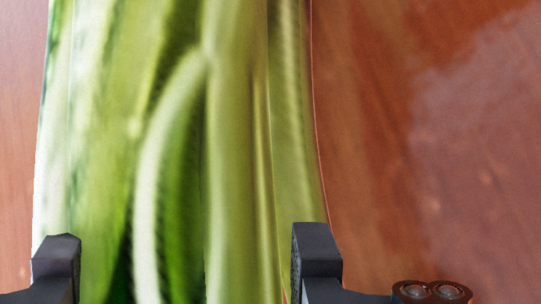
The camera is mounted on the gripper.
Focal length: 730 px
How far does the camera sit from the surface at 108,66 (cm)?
14.4 cm
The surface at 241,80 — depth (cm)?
15.2 cm
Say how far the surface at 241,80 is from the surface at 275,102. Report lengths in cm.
1.6 cm
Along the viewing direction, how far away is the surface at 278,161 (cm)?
16.0 cm
